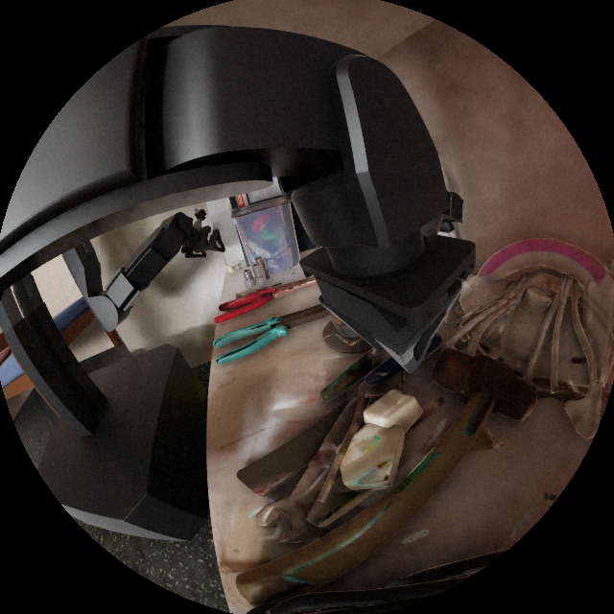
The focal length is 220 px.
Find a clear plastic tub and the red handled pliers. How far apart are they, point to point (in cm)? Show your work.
Clear plastic tub: at (274, 226), depth ~ 50.0 cm
Red handled pliers: at (260, 295), depth ~ 41.5 cm
Gap across the image ~ 17.4 cm
Depth gap = 50.0 - 41.5 = 8.5 cm
Straight-line distance = sqrt(gap across the image**2 + depth gap**2) = sqrt(17.4**2 + 8.5**2) = 19.4 cm
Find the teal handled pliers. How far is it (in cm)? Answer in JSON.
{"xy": [308, 314], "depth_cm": 31.5}
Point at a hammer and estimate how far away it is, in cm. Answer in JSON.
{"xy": [509, 393], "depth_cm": 10.5}
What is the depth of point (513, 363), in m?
0.133
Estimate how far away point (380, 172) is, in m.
0.061
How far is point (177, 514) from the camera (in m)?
0.237
